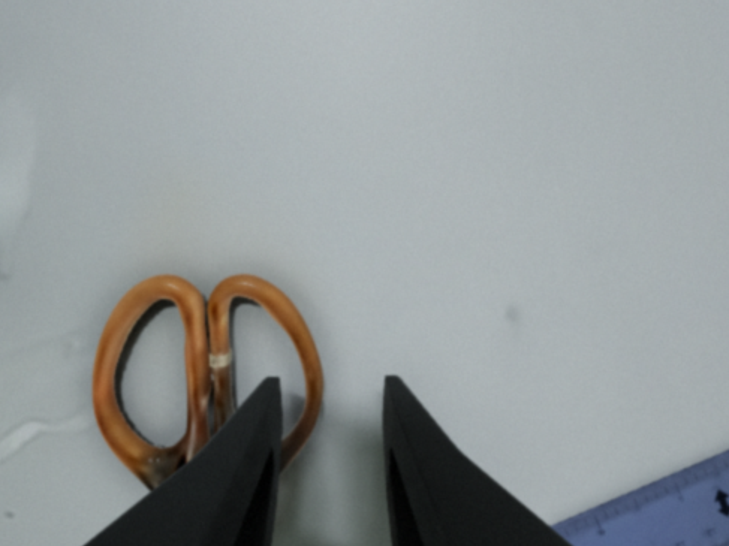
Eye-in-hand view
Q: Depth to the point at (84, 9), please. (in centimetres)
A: 11.9
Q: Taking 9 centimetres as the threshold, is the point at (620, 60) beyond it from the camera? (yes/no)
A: yes
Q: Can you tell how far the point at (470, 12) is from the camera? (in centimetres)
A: 12.4
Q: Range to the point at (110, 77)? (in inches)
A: 4.8
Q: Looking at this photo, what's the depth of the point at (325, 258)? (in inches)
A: 5.2
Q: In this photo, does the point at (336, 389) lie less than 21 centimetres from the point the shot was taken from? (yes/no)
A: yes
